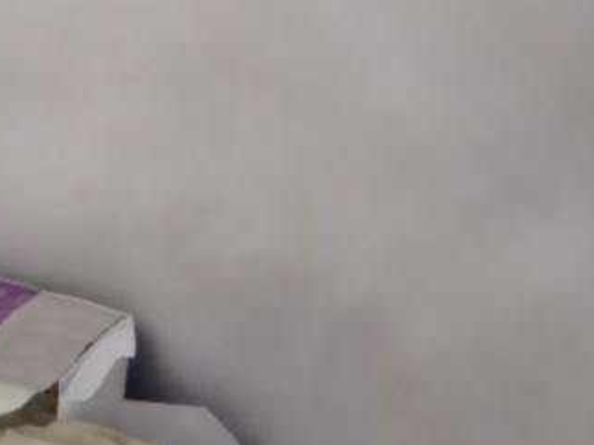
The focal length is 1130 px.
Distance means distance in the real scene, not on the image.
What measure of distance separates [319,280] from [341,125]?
1.5 cm

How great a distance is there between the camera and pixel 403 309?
107 mm

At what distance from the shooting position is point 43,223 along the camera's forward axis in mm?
122

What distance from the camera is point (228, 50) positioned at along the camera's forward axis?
4.39 inches

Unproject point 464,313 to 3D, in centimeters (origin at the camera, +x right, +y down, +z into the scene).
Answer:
(1.5, 0.8, 10.5)

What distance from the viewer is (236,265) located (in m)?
0.113

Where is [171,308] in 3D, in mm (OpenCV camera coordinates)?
(-13, 9, 117)

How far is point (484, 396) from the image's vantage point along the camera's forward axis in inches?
4.13

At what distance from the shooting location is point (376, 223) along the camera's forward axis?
0.107 m

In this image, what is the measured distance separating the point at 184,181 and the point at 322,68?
19mm

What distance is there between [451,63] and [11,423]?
52 millimetres

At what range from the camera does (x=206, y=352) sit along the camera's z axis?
0.116 metres

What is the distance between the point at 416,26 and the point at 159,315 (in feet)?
0.130

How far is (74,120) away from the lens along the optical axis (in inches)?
4.70

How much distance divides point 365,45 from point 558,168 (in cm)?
2.1

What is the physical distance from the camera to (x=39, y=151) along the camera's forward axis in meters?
0.121

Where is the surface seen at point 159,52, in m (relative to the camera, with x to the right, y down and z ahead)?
(-0.014, -0.017, 0.115)
